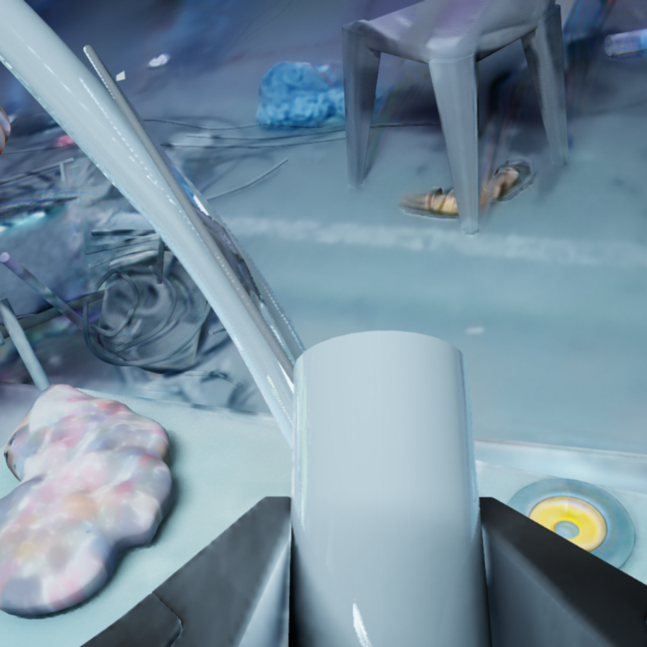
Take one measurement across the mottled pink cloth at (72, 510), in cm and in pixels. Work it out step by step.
Physical size ≈ 10.4 cm
Endpoints: (13, 489), (151, 539)
Size in pixels = sqrt((151 - 13)^2 + (539 - 489)^2) = 147 px
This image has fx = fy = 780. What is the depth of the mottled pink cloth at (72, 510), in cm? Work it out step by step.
Depth = focal length * physical size / size in pixels = 780 * 10.4 / 147 = 55.2 cm
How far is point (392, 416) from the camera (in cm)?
9.2
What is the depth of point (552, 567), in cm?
8.3
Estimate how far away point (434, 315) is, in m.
1.628
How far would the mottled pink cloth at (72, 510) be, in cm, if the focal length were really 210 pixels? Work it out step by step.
Depth = focal length * physical size / size in pixels = 210 * 10.4 / 147 = 14.9 cm
